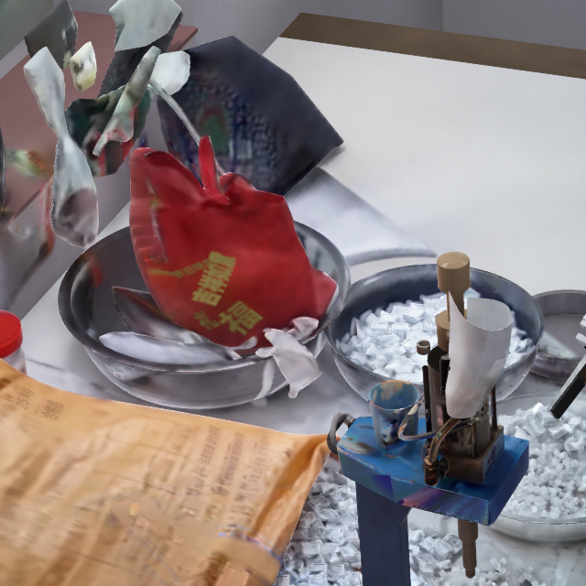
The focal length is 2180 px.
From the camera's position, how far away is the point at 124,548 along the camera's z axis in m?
2.332

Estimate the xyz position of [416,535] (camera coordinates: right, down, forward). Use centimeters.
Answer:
(13.9, 27.4, 247.0)

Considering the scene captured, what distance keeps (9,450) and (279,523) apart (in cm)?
31.2

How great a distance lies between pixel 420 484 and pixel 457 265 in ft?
0.769

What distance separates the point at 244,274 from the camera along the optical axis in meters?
2.632

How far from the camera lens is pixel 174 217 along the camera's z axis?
2.648 meters

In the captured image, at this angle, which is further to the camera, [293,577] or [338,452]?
[293,577]

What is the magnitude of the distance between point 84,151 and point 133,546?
617 mm

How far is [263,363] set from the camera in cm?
265.5

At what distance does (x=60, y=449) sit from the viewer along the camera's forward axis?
8.027ft

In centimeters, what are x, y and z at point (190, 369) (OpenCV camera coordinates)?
(-12.3, 9.2, 262.5)

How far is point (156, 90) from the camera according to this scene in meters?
2.757

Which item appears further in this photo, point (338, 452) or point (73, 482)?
point (73, 482)

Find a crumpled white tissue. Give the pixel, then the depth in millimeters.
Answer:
[290,366], 2624 millimeters

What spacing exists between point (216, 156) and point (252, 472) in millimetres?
742

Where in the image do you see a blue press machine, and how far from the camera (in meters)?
(382, 559), 2.230 meters

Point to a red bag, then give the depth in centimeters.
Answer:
(219, 237), 263.5 centimeters

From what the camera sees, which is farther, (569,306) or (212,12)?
(212,12)

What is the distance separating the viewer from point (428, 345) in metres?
2.010

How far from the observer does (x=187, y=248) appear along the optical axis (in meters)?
2.633
